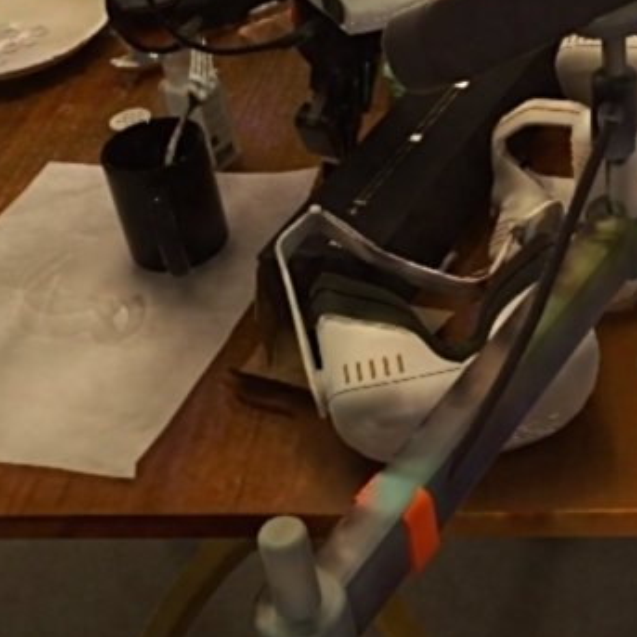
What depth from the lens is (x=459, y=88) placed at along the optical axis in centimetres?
107.8

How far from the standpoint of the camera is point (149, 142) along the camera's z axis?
1.071 meters

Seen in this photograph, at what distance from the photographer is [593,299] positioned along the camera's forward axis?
19.66 inches

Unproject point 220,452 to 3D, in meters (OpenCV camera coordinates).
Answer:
(-0.065, 0.088, 0.893)

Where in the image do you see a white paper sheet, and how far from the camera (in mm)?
[73,322], 1035 mm

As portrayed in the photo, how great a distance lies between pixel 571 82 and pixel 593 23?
64.0 cm

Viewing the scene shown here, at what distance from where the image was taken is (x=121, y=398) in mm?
952

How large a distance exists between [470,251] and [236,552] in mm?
625

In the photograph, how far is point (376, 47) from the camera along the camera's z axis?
3.299 ft

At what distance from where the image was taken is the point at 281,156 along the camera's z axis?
3.857ft

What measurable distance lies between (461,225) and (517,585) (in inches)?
33.83

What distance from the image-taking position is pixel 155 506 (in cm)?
86.4

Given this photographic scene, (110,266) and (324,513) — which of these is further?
(110,266)

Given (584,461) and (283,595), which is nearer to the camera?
(283,595)

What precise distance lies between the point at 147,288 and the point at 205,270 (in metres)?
0.047

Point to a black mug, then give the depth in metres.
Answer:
(149, 212), 1.023 metres

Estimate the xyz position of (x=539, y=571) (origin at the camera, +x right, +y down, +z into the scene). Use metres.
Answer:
(0.292, 0.334, 1.778)

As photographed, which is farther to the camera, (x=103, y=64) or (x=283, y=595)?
(x=103, y=64)

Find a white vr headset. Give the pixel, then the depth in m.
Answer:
(383, 370), 0.792 m

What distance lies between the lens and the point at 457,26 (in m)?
0.437
